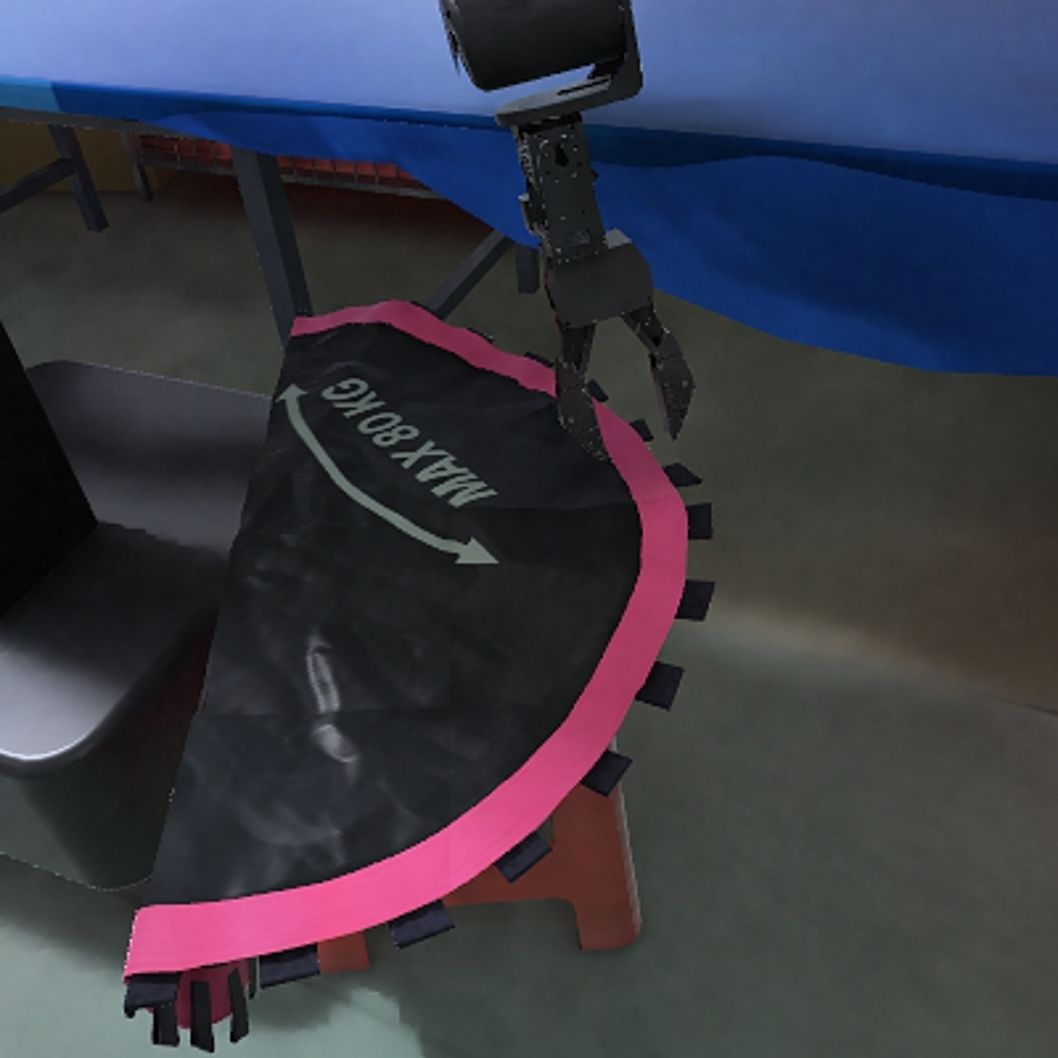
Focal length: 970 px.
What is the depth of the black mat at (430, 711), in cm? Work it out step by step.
Actual span: about 32.5 cm
Endpoints: (209, 652), (629, 765)
Span in the image = sqrt((629 - 209)^2 + (765 - 652)^2) = 435 px
Depth = focal length * actual span / span in the image = 970 * 32.5 / 435 = 72.5 cm
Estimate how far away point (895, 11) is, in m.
1.207
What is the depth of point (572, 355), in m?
0.811
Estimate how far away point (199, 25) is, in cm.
132.6
